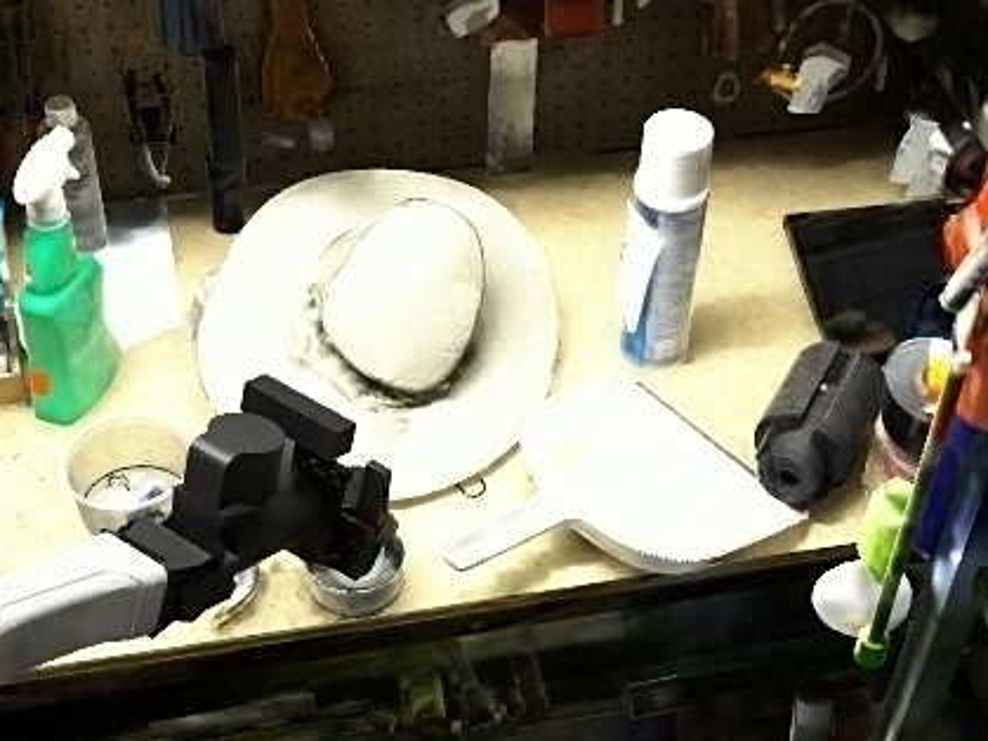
check: width of the spray can at (656, 279) < 0.1 metres?
(A) No
(B) Yes

B

Between the spray can at (656, 279) and the white dustpan at (668, 522), what's the distance?
(A) 0.14 metres
(B) 0.39 metres
(C) 0.23 metres

C

